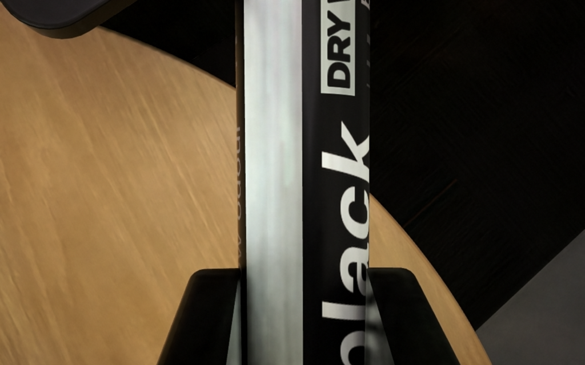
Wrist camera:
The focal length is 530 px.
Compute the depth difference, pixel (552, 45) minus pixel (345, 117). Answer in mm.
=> 954
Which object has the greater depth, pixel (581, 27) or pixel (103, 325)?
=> pixel (581, 27)
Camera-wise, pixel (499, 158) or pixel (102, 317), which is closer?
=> pixel (102, 317)
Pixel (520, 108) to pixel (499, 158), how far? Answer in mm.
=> 104
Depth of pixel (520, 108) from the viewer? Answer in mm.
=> 1011
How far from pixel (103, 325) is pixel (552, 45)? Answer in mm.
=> 1000
